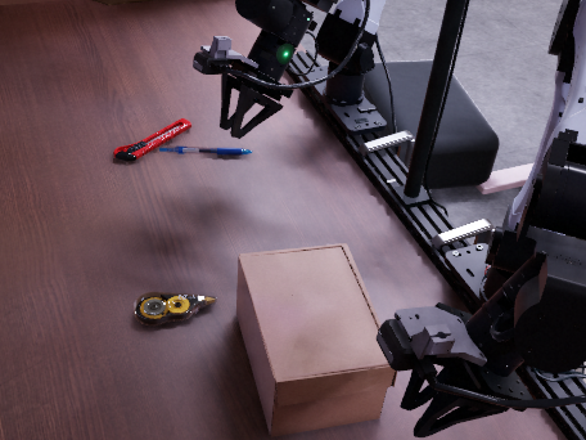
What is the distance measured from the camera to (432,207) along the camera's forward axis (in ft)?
3.98

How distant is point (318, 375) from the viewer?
33.32 inches

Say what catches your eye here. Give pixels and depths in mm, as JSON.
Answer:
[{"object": "brown cardboard container", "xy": [312, 364], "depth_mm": 856}, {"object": "red utility knife", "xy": [148, 147], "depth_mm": 1271}, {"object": "blue pen", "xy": [230, 152], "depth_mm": 1284}]

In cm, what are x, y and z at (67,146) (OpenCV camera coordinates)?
(-35.5, -11.6, 127.5)

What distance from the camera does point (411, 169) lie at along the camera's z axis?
117.2cm

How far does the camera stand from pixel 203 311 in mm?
1033

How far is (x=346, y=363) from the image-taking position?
0.86m

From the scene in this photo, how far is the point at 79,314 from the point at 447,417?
1.643 ft

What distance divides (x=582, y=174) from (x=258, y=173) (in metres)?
0.69

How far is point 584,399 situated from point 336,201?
0.66 m

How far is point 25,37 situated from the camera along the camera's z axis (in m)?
1.52

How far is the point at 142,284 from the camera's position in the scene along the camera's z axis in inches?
41.75

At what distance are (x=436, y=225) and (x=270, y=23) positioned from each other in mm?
372

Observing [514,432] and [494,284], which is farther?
[494,284]

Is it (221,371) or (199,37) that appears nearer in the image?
(221,371)

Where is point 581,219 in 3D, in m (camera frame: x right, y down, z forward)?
(0.224, -0.001, 0.628)

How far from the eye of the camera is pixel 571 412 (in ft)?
3.07

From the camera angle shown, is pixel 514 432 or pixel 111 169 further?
pixel 111 169
